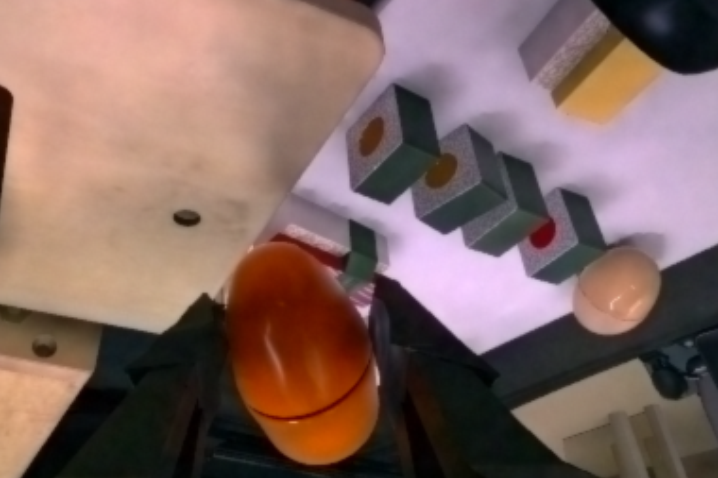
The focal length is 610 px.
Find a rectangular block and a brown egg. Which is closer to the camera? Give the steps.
Rectangular block: at (582, 23), depth ≈ 22.1 cm
Brown egg: at (616, 284), depth ≈ 34.9 cm
Comparison: 22.1 < 34.9
Closer to the camera: rectangular block
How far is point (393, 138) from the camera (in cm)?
25.1
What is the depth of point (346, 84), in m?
0.135
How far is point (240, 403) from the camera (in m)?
0.590
